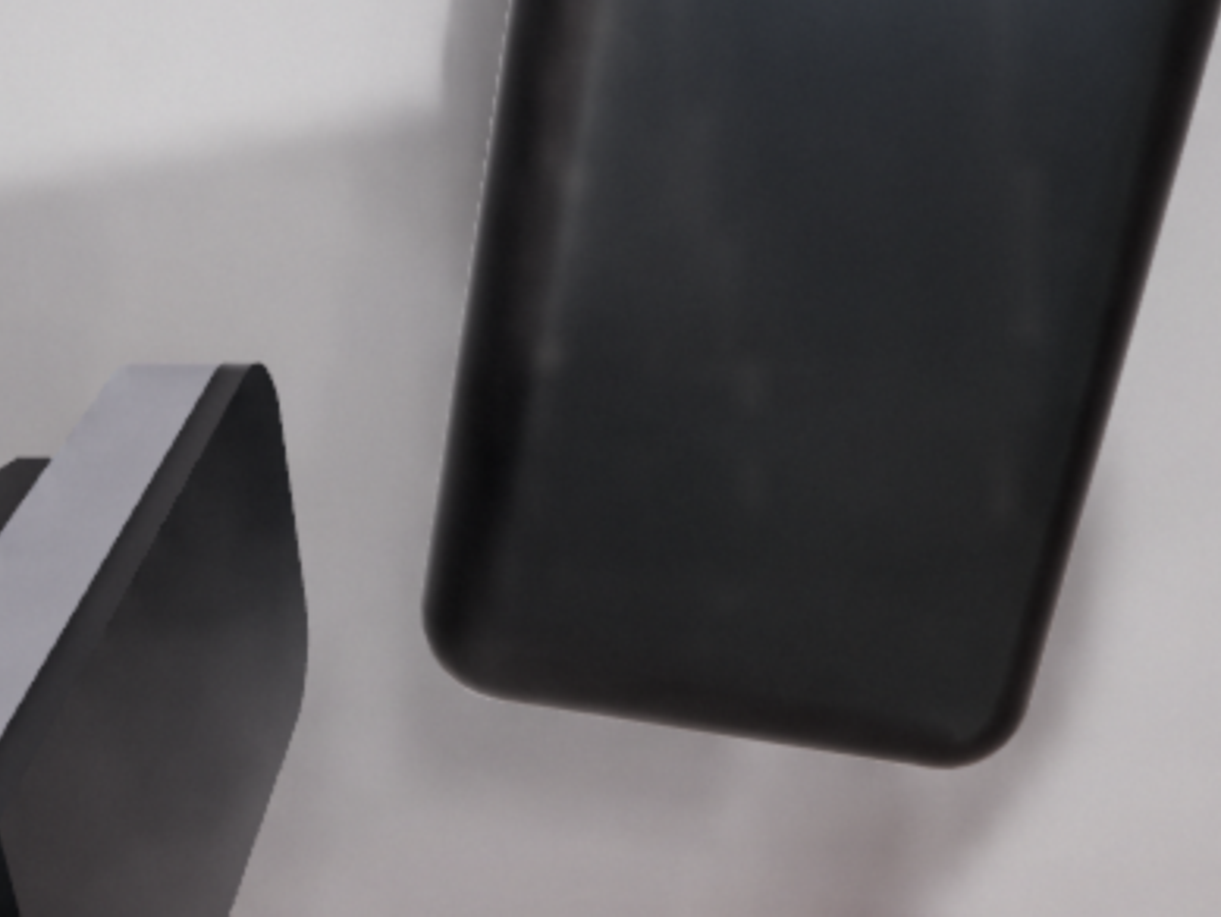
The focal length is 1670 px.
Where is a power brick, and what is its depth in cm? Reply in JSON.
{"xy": [795, 224], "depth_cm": 9.3}
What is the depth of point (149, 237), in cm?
18.3
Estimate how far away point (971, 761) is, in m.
0.105
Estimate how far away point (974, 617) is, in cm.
10.0
